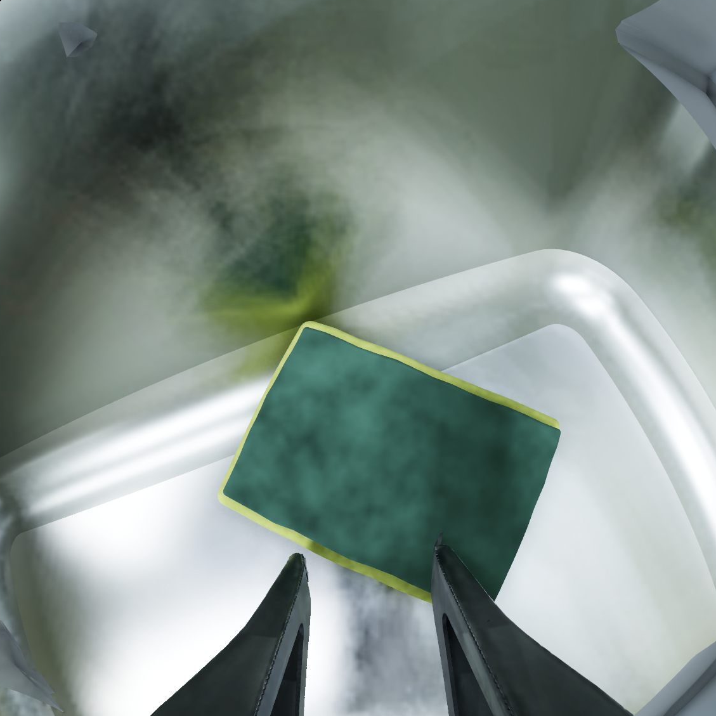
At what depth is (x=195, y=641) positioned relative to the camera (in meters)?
0.096

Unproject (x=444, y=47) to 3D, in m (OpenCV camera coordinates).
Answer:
(0.020, -0.076, 0.064)

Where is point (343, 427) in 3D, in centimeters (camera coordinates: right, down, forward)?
(-0.4, 2.1, 10.6)

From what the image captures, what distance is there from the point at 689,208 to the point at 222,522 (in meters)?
0.229

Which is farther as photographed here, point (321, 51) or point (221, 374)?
point (221, 374)

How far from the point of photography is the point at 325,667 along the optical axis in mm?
94

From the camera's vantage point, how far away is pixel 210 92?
0.056 m

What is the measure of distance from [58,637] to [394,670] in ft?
0.489

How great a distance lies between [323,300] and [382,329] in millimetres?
32

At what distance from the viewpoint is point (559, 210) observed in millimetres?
133

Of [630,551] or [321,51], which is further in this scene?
[630,551]

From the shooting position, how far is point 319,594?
0.108 metres

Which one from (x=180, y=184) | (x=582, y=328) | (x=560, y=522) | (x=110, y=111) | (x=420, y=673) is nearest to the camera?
(x=110, y=111)

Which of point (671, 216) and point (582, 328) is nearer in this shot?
point (671, 216)

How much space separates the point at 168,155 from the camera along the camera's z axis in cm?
6.3

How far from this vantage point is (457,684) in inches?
2.42

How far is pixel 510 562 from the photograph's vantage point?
8.7 cm

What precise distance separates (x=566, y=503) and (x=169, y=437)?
0.164 metres

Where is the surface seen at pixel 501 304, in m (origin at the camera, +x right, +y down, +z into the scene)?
(0.068, -0.026, 0.161)

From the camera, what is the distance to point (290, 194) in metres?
0.086

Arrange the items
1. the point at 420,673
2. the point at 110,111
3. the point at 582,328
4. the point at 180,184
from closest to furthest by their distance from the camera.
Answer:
the point at 110,111 < the point at 180,184 < the point at 420,673 < the point at 582,328

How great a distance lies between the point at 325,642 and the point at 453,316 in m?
0.142

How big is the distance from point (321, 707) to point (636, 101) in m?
0.253
